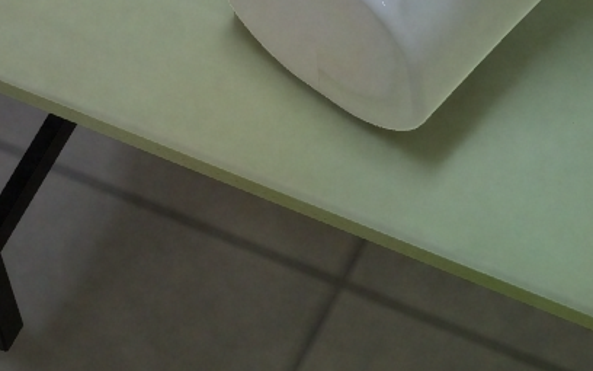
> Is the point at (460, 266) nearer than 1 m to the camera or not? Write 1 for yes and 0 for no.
0
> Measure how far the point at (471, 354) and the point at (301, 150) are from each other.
About 0.78 m.
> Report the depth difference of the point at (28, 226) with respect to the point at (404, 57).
About 1.00 m.
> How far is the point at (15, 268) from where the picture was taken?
About 3.33 m.
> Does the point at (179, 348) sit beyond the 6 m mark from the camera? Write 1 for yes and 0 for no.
0
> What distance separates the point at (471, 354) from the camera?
About 3.24 m.
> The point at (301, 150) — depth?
About 2.52 m.
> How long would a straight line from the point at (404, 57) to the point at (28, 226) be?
About 1.08 m.
